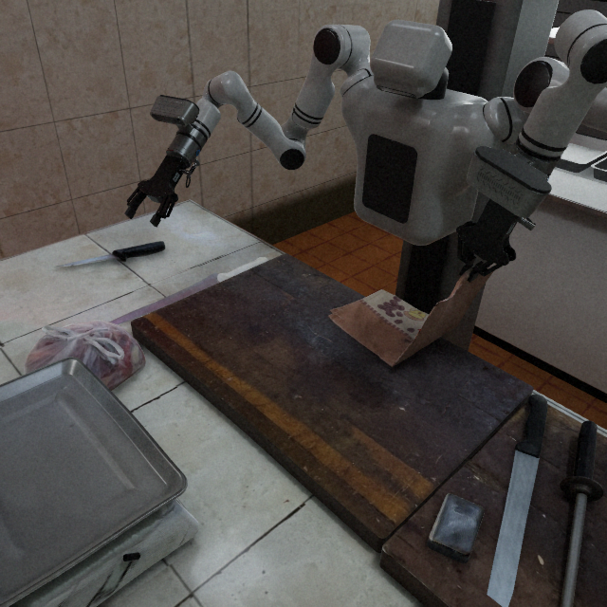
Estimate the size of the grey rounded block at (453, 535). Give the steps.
Actual size ≈ 7.8 cm
Opposite edges: (445, 555), (468, 500)
Size in the image = √((468 − 445)² + (555 − 500)²) = 60 px
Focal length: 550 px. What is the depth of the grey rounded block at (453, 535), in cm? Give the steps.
Depth = focal length × actual size ÷ size in the image = 550 × 7.8 ÷ 60 = 71.5 cm
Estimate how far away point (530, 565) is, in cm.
66.1
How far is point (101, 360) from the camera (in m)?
0.89
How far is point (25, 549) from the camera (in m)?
0.59
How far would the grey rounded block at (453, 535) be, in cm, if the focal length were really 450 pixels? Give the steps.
Depth = focal length × actual size ÷ size in the image = 450 × 7.8 ÷ 60 = 58.5 cm
